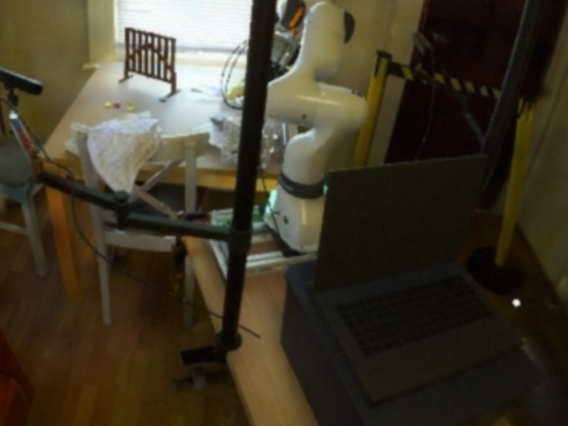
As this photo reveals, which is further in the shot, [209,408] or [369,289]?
[209,408]

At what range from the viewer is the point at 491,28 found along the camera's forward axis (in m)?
2.29

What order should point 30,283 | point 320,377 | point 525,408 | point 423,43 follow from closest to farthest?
point 320,377 → point 423,43 → point 525,408 → point 30,283

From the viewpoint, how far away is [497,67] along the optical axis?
2.42 metres

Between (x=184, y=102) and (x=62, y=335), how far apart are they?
1.07 meters

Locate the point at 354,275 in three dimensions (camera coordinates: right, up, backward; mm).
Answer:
(129, -114, -904)

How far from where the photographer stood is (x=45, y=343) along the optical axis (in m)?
1.78

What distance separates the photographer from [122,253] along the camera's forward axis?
88.23 inches

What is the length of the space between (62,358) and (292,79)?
1376 mm

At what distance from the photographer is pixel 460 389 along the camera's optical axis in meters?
0.78

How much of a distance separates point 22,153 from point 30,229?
0.33 metres

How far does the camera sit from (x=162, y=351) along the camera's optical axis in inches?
73.36

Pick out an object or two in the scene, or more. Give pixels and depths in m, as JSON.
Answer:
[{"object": "white cloth", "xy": [139, 141], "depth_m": 1.359}]

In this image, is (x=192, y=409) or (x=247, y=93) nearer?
(x=247, y=93)

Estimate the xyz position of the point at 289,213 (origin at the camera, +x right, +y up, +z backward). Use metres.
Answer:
(0.014, -0.002, -1.274)

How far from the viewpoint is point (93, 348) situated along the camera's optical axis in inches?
71.27

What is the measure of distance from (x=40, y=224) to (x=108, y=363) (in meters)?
0.95

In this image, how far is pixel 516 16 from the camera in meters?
2.25
